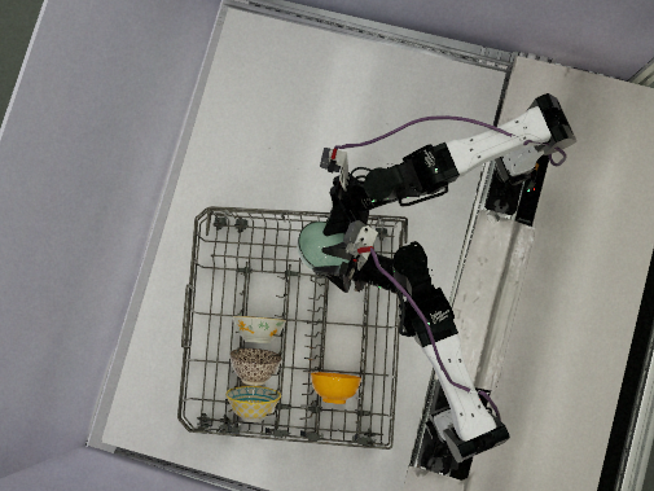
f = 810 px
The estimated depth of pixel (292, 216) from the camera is 6 feet.
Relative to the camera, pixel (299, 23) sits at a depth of 7 feet.
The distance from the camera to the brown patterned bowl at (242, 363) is 6 feet.
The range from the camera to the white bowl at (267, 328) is 6 feet.
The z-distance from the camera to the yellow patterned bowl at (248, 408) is 6 feet.
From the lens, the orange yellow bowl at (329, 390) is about 6 feet away.
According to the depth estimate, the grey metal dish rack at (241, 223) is 6 feet from the camera.
